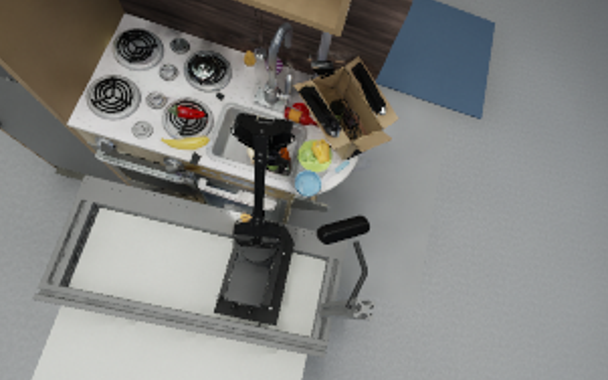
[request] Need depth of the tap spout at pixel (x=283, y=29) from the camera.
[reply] 35.2 inches.
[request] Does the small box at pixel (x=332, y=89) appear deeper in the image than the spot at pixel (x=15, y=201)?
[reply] No.
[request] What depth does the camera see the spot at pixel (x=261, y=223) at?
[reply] 29.4 inches.
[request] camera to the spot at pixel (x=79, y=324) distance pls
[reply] 33.3 inches.
